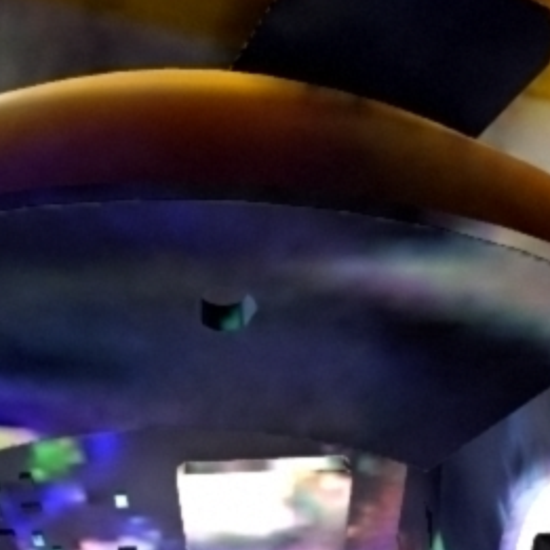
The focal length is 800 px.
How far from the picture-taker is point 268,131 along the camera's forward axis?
4.3 cm

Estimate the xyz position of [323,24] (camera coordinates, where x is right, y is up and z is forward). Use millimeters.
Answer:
(4, 23, 72)

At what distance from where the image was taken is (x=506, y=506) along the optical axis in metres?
0.093

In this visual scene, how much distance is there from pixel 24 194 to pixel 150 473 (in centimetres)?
3.5

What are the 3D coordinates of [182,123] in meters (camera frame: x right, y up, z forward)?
(-0.005, 0.008, 0.043)

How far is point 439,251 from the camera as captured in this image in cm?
4.3

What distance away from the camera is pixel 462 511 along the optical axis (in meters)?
0.106

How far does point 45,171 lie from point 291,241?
0.043ft

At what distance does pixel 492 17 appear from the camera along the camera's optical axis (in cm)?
7.2

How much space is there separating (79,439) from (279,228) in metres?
0.031

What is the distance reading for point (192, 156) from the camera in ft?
0.133

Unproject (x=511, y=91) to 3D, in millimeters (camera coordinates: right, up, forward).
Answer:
(23, 18, 79)

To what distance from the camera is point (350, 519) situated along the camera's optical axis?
73mm

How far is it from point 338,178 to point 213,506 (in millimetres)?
37

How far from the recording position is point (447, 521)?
0.110 metres

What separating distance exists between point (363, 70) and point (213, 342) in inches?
1.56

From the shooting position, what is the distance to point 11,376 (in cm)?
4.7

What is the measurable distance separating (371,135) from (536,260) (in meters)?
0.011
